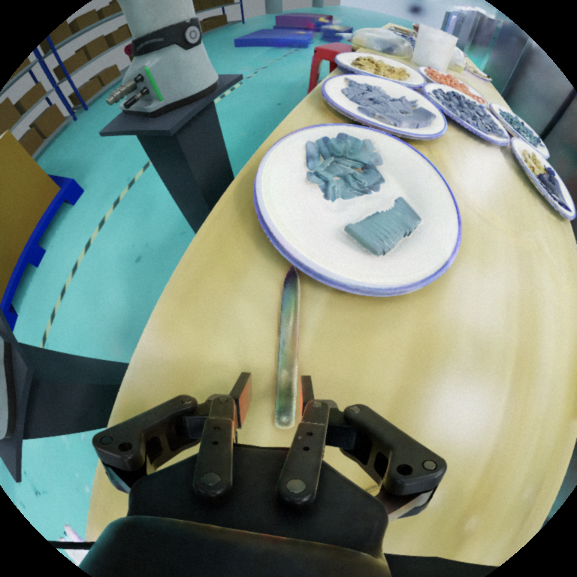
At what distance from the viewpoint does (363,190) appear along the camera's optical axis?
0.705 feet

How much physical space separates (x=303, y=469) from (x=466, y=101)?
668 millimetres

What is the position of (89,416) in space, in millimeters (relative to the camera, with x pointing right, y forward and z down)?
(-426, 338, 275)

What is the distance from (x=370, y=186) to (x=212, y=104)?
41.3cm

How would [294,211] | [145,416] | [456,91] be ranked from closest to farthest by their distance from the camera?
[145,416] → [294,211] → [456,91]

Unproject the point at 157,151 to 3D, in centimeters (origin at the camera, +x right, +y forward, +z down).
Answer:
(-28.4, 40.9, -29.8)

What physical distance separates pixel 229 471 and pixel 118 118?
599 mm

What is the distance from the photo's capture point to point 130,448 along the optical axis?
0.064m

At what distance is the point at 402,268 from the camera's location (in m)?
0.180

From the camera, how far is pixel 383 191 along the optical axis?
0.724ft

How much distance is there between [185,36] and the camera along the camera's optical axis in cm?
19.7

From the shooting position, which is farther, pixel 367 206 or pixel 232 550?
pixel 367 206

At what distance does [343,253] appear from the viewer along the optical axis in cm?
19.1

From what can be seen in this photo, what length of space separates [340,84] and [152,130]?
0.322m

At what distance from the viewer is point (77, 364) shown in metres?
0.366

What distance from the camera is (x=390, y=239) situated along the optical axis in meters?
0.190

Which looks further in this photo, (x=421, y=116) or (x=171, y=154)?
(x=171, y=154)
